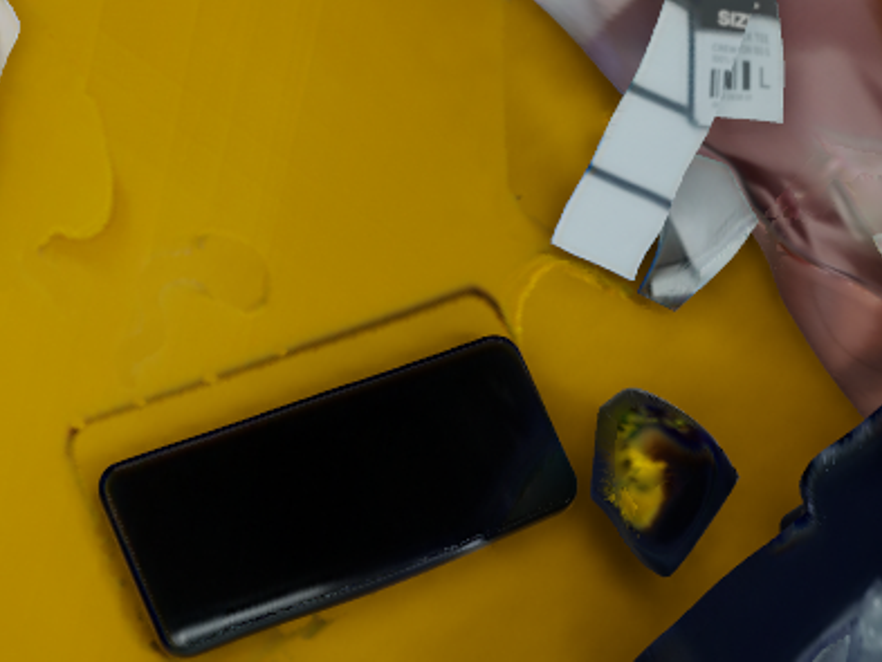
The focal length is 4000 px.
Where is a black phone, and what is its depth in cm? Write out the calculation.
Position in the image: (247, 508)
Endpoints: (128, 569), (549, 419)
Span in pixels = sqrt((549 - 128)^2 + (569 - 419)^2) = 447 px
True span ≈ 17.7 cm
Distance = focal length * true span / span in pixels = 4000 * 17.7 / 447 = 158.4 cm
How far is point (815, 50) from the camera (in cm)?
159.7
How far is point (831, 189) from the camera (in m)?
1.57
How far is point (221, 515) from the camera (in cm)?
153.7
